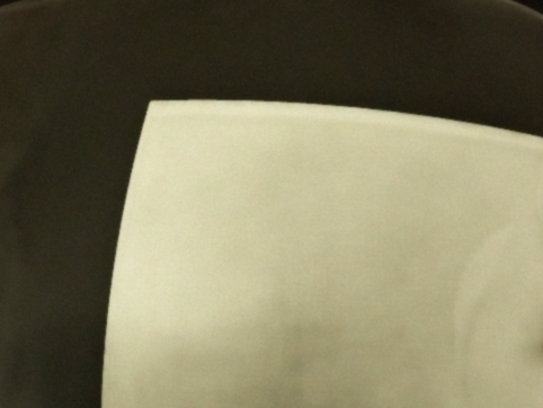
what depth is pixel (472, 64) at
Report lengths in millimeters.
131
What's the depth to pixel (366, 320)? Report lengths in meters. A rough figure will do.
0.10
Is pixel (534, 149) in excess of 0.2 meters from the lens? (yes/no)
No.
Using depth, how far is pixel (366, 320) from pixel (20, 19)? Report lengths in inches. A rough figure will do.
9
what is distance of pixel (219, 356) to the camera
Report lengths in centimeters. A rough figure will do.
10
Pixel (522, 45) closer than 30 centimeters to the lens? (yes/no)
Yes.
